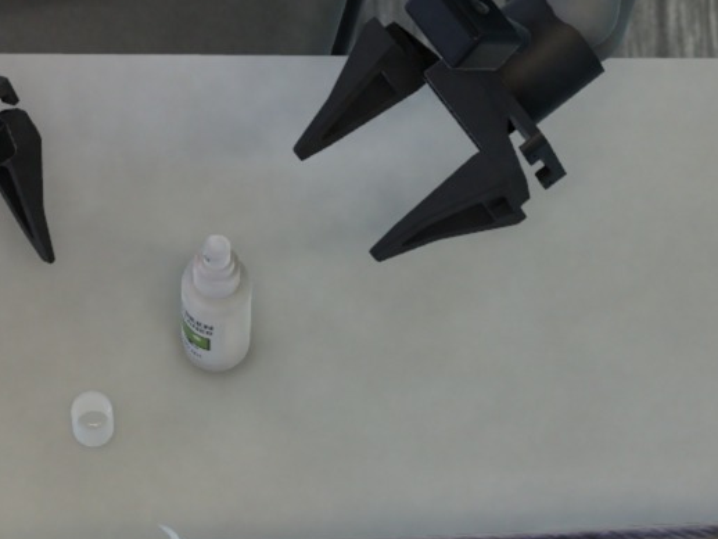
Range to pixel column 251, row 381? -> 1.66m
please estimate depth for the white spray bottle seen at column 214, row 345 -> 1.63m
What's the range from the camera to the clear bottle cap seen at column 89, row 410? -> 1.62m
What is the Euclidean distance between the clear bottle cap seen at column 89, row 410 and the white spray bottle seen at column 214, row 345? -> 0.07m
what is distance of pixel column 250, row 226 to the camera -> 1.70m
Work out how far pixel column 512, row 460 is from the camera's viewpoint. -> 1.65m
